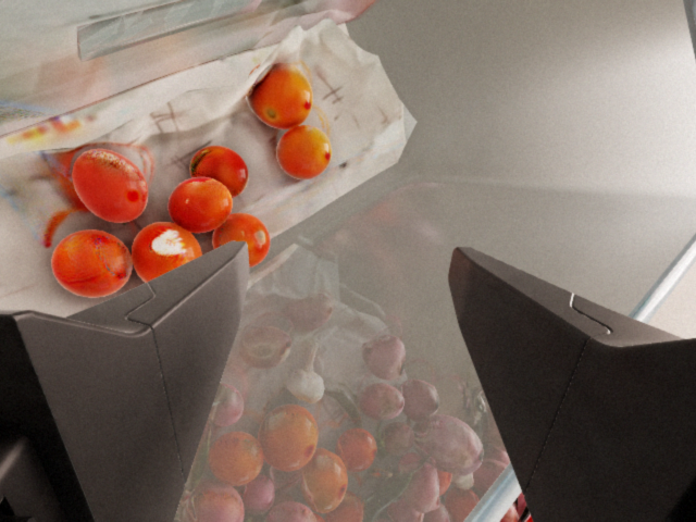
1. Figure out whether the surface at x=36, y=224 or the orange tomato at x=283, y=101 is nearer the camera.
the surface at x=36, y=224
2. What depth does the camera see the surface at x=255, y=222 at?
330 mm
3. Need depth of the surface at x=285, y=178 from the camera.
381 mm
4. Figure out whether the surface at x=218, y=263 or the surface at x=74, y=307 is nearer the camera.
the surface at x=218, y=263
5. Depth to the surface at x=472, y=255, please.
103 mm
6. Need depth of the surface at x=116, y=135 from the camera.
273 mm
